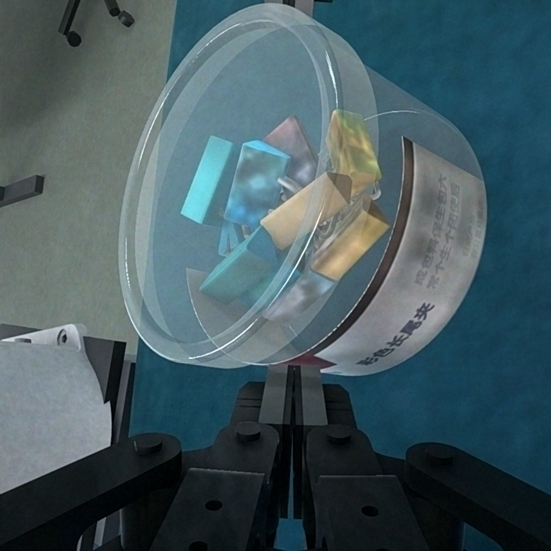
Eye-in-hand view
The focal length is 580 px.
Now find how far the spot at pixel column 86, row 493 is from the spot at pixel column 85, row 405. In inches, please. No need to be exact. 15 in.
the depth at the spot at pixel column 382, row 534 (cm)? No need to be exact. 8 cm.
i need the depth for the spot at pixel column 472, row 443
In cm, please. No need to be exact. 27 cm.
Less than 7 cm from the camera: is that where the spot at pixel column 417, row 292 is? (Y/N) N.
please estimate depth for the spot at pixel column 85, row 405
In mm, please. 444 mm.
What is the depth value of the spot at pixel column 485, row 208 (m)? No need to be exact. 0.16 m.
